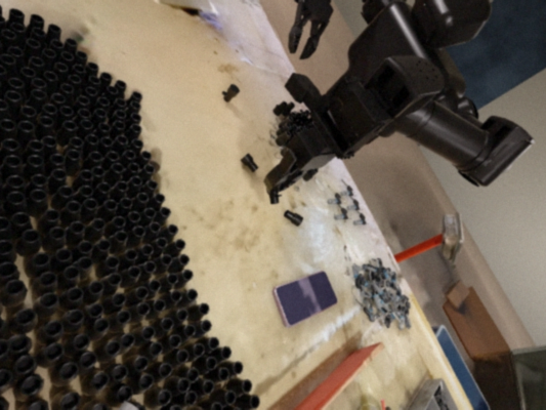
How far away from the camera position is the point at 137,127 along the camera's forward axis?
0.55 meters

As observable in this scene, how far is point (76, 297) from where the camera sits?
1.297ft

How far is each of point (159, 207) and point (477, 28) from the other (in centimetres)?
88.1

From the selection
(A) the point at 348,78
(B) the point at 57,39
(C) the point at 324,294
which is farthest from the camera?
(C) the point at 324,294

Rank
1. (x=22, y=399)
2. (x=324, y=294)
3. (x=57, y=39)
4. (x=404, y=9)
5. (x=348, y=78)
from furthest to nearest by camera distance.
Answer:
(x=404, y=9) > (x=324, y=294) > (x=57, y=39) > (x=348, y=78) > (x=22, y=399)

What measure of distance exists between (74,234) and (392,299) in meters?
0.74

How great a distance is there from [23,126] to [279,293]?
48.1 centimetres

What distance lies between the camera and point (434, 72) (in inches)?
19.13

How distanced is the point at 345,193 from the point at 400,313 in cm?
36.0

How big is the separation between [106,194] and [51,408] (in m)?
0.26

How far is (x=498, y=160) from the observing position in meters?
0.58

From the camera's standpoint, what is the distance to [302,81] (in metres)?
0.54

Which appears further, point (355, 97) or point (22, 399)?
point (355, 97)

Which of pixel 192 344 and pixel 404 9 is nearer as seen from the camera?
pixel 192 344

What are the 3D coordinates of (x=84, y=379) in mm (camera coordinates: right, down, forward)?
(-220, 205, 374)

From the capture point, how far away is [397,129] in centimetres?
53.9

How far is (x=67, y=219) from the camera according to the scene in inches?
17.07

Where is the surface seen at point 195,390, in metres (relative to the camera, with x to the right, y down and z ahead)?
(-0.106, 0.254, 0.433)

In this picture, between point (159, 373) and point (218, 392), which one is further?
point (218, 392)

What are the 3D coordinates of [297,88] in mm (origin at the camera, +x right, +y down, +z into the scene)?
(43, -201, 537)

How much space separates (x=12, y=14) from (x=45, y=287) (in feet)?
1.41

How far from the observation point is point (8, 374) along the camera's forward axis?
323 millimetres

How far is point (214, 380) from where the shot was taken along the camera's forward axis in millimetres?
450
